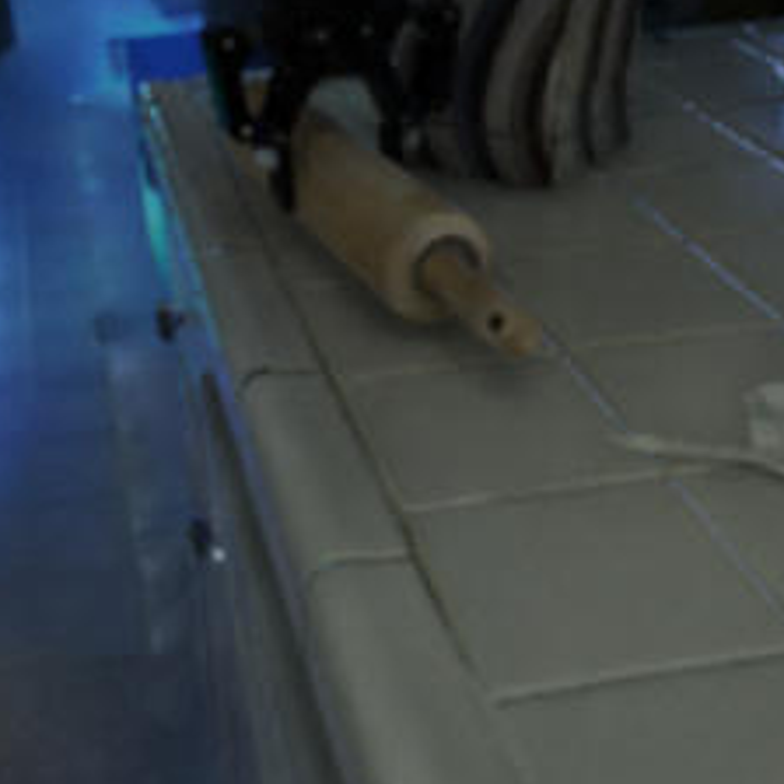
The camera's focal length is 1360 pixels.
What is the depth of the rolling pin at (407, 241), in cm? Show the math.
Physical size ≈ 5.5 cm
Opposite edges: (373, 289), (441, 196)
Size in pixels = √((441 - 373)² + (289 - 196)²) = 115 px
Distance = focal length · physical size / size in pixels = 1360 · 5.5 / 115 = 65.0 cm
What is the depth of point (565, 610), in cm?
46.3
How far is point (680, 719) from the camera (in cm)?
41.3
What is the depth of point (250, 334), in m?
0.663
